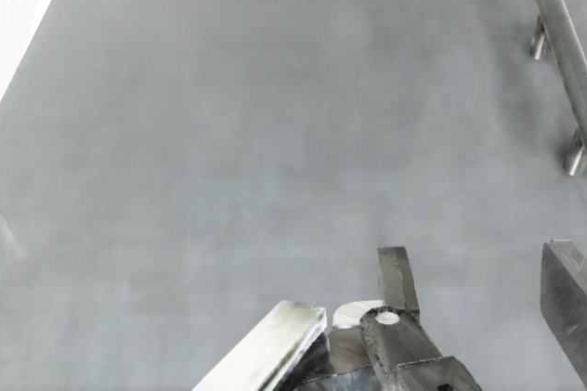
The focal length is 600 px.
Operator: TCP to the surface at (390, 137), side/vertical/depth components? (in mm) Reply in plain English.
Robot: Head 15 mm to the left, 12 mm up and 118 mm forward.
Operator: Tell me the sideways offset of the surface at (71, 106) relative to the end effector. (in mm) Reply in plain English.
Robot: Around 170 mm to the left.
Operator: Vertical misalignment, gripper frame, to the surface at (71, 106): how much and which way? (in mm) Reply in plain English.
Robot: Move 22 mm up.
